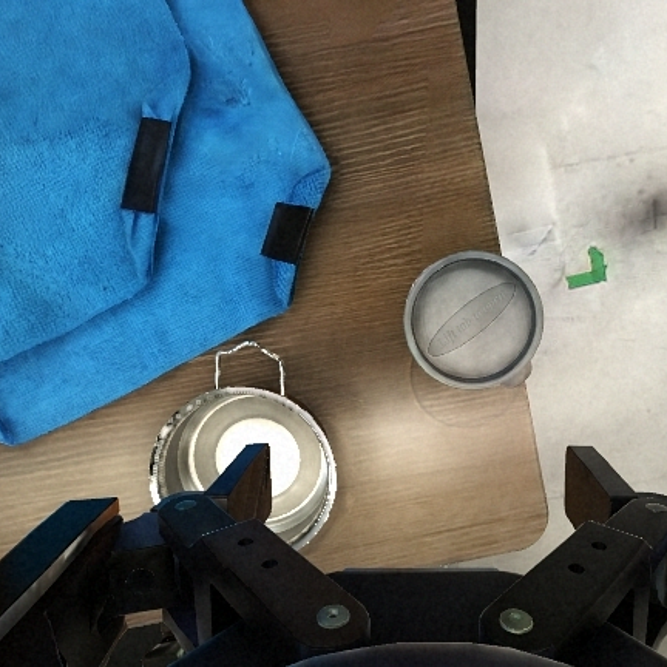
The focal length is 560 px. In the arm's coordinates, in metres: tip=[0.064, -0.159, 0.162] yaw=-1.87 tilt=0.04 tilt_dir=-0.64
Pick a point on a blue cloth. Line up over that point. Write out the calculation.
Blue cloth: at (81, 115)
Spot straight below the gripper: (409, 375)
Gap right in the picture: about -0.176 m
Gap up in the picture: about 0.143 m
Picture right, in the arm's axes = (cos(yaw), sin(yaw)) = (cos(-1.87), sin(-1.87)) = (-0.295, -0.956)
Picture up, in the arm's axes = (-sin(yaw), cos(yaw)) = (0.956, -0.295)
Move = gap right * picture right + gap up * picture up = -0.176 * (-0.295, -0.956) + 0.143 * (0.956, -0.295) = (0.189, 0.126) m
New position = tip + move = (0.064, -0.159) + (0.189, 0.126) = (0.253, -0.033) m
Distance to move = sqrt(0.189^2 + 0.126^2) = 0.227 m
Lined up before the move (within 0.02 m)? 0.227 >= 0.02, so no
